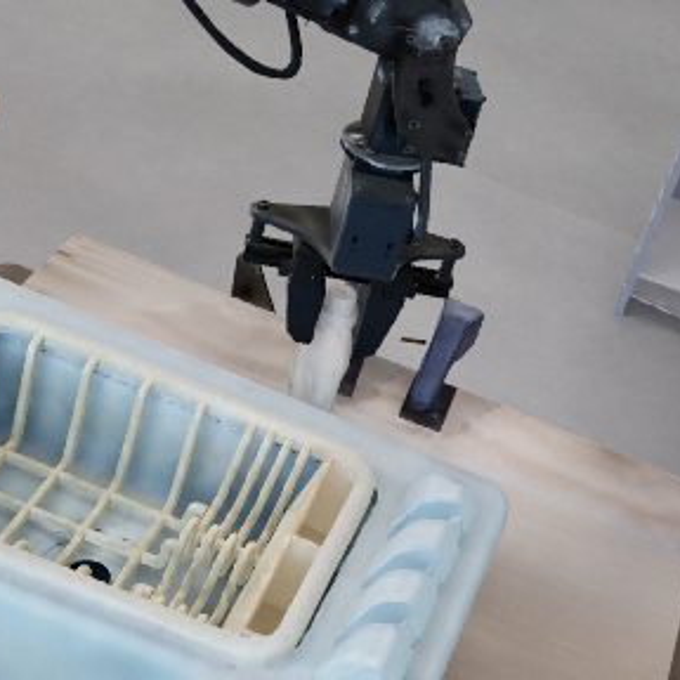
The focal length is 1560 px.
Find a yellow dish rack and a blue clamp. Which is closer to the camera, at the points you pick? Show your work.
Yellow dish rack: pixel (289, 572), depth ≈ 62.3 cm
Blue clamp: pixel (463, 329), depth ≈ 84.1 cm
Comparison: 62.3 < 84.1
Closer to the camera: yellow dish rack
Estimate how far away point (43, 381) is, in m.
0.673
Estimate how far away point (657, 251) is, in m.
2.332
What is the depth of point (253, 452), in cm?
66.8
